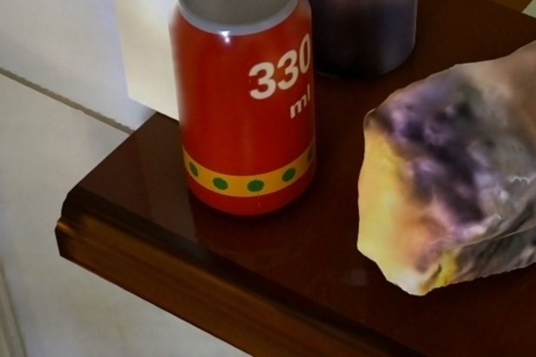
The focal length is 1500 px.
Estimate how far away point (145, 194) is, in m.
0.752
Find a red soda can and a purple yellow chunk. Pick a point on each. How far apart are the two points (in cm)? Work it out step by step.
Red soda can: at (245, 120), depth ≈ 69.1 cm
Purple yellow chunk: at (517, 193), depth ≈ 67.6 cm
Offset across the image ≈ 12.9 cm
Depth offset = 69.1 - 67.6 = 1.5 cm
Distance = √(offset across the image² + depth offset²) = √(12.9² + 1.5²) = 13.0 cm
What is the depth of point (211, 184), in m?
0.723
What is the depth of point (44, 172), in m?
0.900
